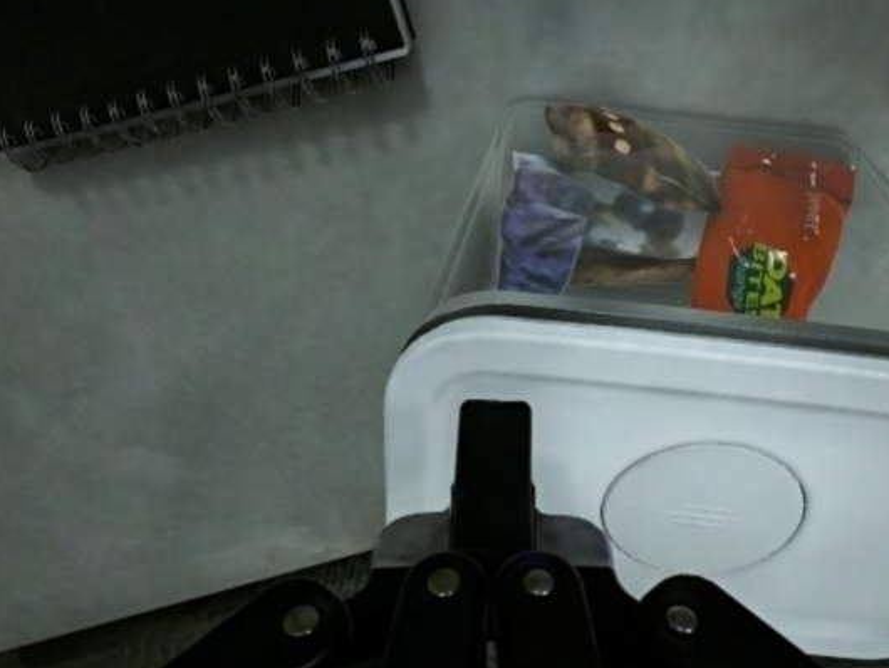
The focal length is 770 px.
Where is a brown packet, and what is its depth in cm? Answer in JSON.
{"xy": [591, 120], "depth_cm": 27.1}
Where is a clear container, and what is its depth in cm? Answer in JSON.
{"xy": [596, 219], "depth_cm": 20.9}
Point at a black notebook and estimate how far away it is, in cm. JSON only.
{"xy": [227, 7], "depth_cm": 26.2}
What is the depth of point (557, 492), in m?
0.194
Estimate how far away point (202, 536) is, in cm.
48.4
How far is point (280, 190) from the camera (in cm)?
32.9
